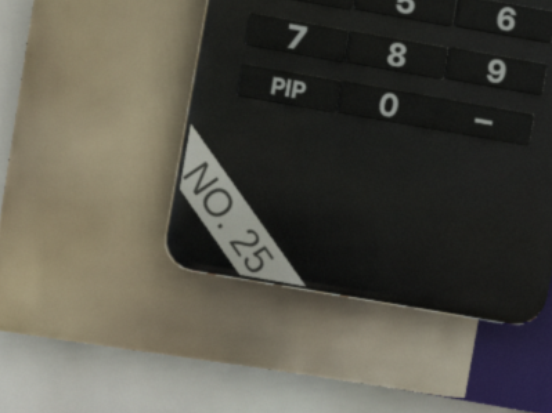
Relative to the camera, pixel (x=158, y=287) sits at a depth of 12.2 centimeters.
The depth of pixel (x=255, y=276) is 9.9 centimeters.
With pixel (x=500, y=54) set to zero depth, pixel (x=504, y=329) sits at 3.1 centimeters.
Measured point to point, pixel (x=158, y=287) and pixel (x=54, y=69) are 4.2 centimeters apart.
